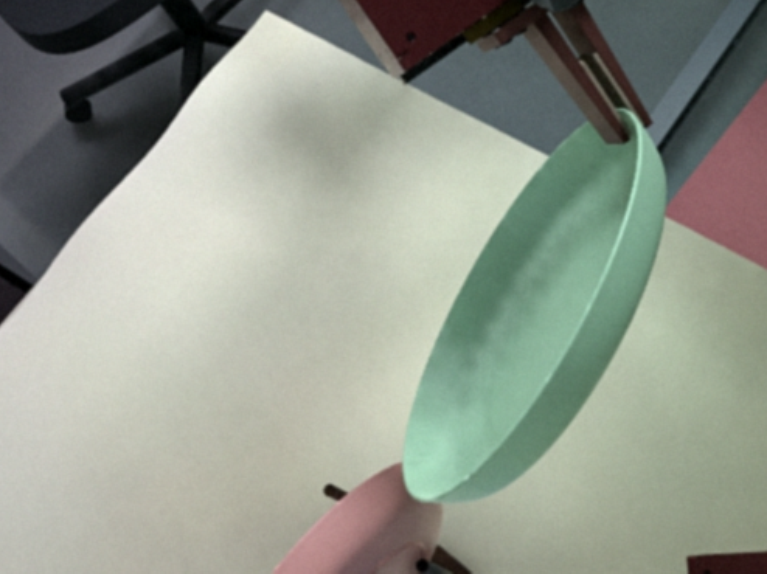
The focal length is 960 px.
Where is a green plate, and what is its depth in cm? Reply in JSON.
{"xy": [545, 286], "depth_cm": 47.3}
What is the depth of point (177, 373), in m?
0.79
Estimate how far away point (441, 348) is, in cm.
51.2
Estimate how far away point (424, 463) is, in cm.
45.3
